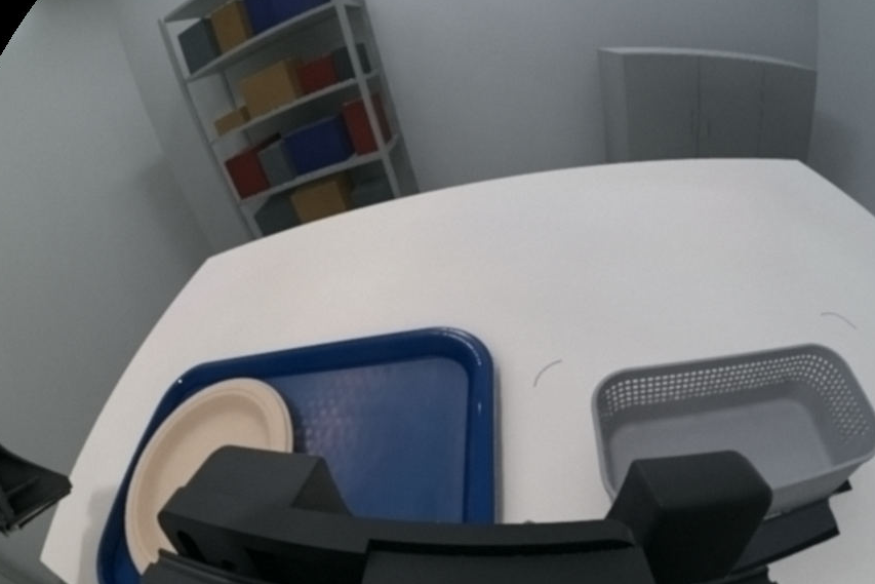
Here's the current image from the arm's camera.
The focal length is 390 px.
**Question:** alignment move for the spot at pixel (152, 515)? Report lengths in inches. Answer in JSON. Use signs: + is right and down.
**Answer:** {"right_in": -12.8, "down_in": 4.9}

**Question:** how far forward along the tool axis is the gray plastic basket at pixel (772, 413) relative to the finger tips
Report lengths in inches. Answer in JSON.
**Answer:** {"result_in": 3.5}

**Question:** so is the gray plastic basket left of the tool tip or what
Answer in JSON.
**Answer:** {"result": false}

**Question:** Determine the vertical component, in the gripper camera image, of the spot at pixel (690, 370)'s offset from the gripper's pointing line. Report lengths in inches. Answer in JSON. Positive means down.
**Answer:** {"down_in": -0.9}

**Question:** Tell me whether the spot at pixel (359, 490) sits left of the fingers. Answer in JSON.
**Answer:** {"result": true}

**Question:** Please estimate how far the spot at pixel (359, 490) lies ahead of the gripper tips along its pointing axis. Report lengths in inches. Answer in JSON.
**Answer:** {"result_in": 3.7}

